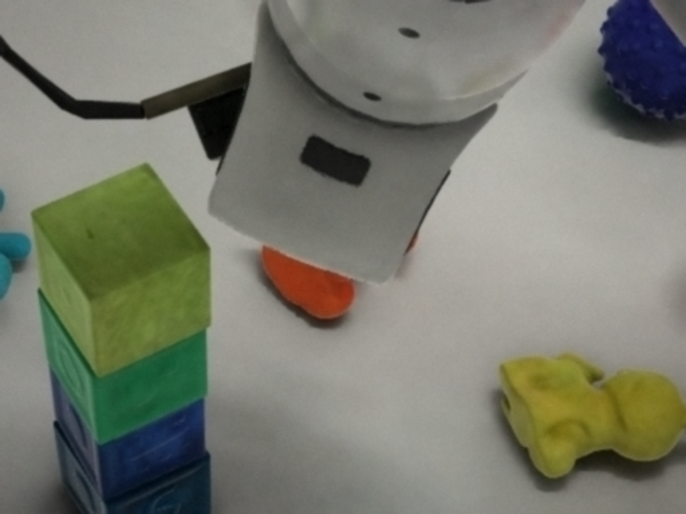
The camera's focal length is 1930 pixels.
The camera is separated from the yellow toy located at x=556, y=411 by 0.949 metres.
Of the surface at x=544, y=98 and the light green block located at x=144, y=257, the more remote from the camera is the surface at x=544, y=98.
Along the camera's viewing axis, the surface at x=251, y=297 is 1.026 metres out.
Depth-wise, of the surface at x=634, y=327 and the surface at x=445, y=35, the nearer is the surface at x=445, y=35.
